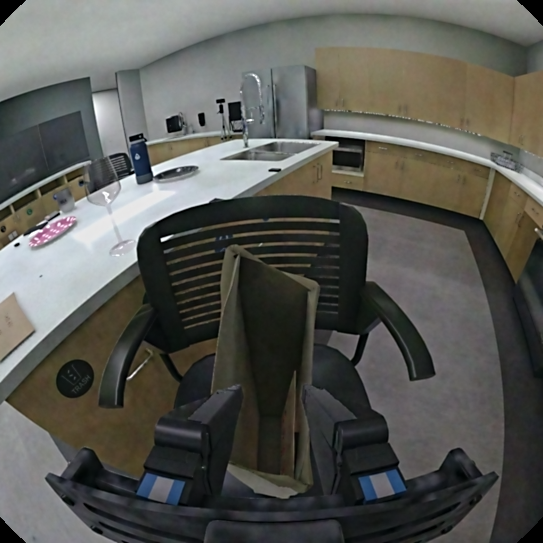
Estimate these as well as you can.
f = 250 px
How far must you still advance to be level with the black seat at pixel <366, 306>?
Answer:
~35.3 centimetres
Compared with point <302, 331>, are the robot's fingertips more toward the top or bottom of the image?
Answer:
bottom
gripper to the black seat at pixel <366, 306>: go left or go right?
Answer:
right
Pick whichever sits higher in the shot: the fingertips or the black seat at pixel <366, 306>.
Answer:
the black seat at pixel <366, 306>
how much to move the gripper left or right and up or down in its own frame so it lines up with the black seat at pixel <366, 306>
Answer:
right: 20.2 centimetres, then down: 5.9 centimetres
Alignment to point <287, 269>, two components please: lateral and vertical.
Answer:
right: 3.3 centimetres, then up: 1.5 centimetres
